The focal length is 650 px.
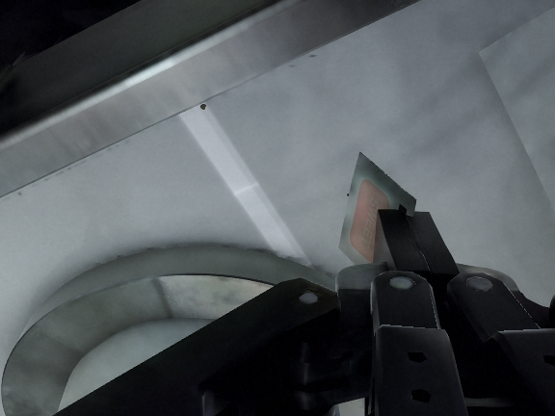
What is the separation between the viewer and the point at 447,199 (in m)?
0.232

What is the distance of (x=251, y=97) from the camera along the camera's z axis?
207mm

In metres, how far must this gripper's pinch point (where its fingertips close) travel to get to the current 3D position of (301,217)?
0.069

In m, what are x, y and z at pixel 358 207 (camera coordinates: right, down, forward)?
(0.022, 0.000, 0.177)

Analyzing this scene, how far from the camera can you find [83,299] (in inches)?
9.33

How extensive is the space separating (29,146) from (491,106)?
15.2 centimetres

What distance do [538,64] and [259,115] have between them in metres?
0.088

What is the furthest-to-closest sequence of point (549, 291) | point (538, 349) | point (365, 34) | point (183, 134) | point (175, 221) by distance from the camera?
1. point (549, 291)
2. point (175, 221)
3. point (183, 134)
4. point (365, 34)
5. point (538, 349)

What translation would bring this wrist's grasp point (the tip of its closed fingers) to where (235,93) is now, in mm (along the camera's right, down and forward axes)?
(-46, -46, 34)

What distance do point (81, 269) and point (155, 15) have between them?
99 mm

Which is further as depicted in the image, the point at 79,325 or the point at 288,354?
the point at 79,325

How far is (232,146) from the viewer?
218 mm

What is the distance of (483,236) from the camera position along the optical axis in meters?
0.243

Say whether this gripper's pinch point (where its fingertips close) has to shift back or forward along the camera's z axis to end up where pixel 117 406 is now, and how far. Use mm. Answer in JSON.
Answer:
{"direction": "back", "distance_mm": 80}

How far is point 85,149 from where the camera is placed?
8.53 inches

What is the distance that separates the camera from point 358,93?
0.206 meters

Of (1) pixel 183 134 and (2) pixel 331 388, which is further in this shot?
(1) pixel 183 134

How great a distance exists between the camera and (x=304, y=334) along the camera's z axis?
0.376ft

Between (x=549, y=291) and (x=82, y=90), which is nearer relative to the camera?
(x=82, y=90)

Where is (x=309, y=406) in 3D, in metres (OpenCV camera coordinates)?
(0.006, 0.038, 0.123)

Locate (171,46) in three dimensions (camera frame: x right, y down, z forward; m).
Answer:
(-0.032, -0.050, 0.201)

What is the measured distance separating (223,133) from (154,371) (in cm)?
12.5

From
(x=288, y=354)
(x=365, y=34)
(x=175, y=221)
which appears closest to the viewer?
(x=288, y=354)

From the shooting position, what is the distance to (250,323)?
0.112 metres

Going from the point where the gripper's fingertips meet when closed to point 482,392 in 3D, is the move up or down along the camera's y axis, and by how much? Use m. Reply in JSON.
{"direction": "down", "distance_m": 0.021}

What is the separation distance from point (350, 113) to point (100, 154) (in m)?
0.084

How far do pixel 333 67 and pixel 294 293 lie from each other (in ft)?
0.327
